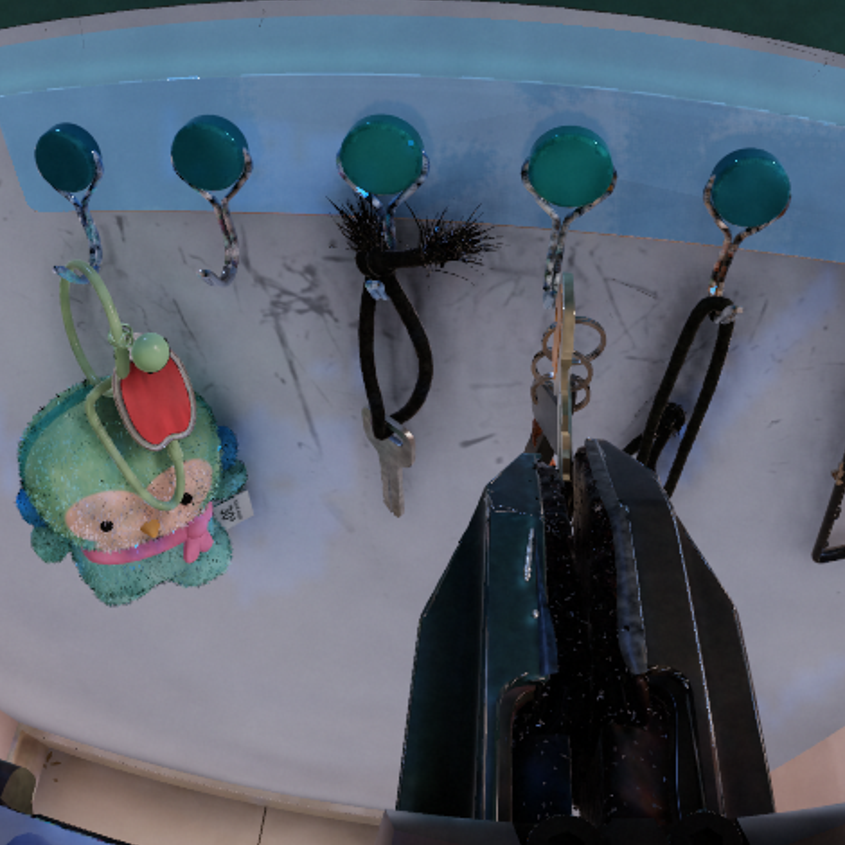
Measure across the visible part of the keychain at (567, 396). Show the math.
True size: about 1.4 cm
Opposite edges: (530, 389), (589, 400)
Size in the image = sqrt((589 - 530)^2 + (400 - 389)^2) = 60 px
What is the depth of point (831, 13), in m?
0.126
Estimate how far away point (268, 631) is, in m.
0.388
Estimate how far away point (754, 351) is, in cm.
19.9
